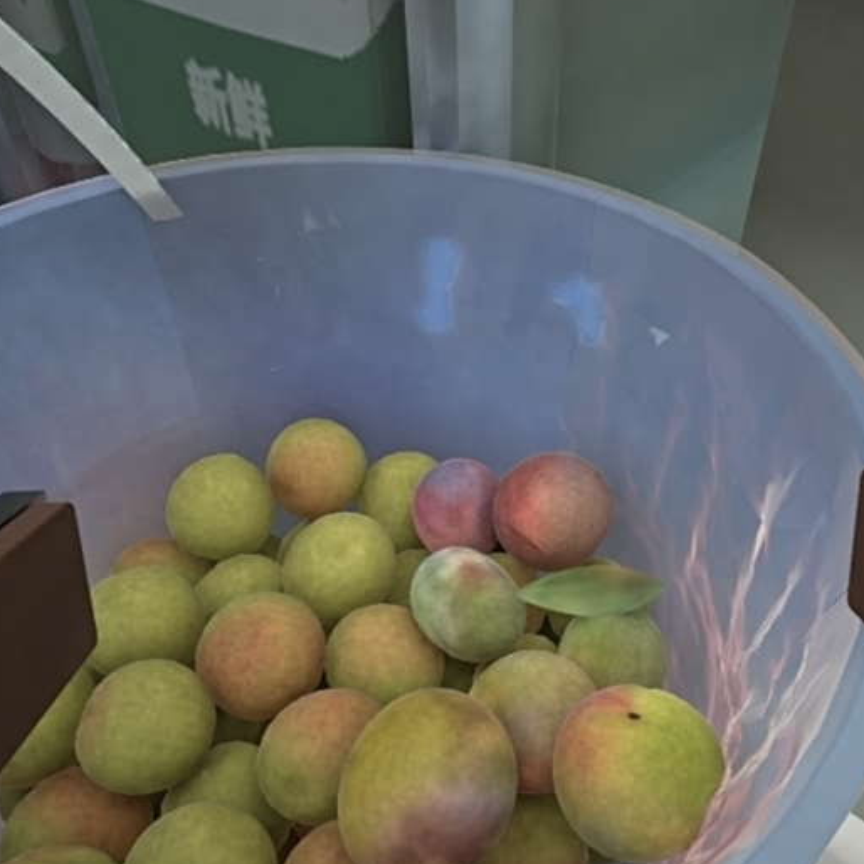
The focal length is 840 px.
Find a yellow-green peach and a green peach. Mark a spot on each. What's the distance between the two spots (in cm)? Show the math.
Yellow-green peach: pixel (431, 750), depth ≈ 23.7 cm
Green peach: pixel (663, 762), depth ≈ 23.1 cm
Offset in the image plane ≈ 6.5 cm
Depth offset = 23.7 - 23.1 = 0.6 cm
Total distance = √(offset in the image plane² + depth offset²) = √(6.5² + 0.6²) = 6.5 cm
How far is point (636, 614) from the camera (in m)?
0.32
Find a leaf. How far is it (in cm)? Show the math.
Position in the image: (636, 590)
Edges: (516, 590), (663, 590)
Size in the image = 663 - 516 = 147 px
True size ≈ 5.5 cm
Depth = focal length · true size / size in the image = 840 · 5.5 / 147 = 31.4 cm
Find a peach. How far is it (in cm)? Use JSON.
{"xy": [259, 631], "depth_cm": 30.8}
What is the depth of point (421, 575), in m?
0.32
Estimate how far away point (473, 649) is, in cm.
30.7
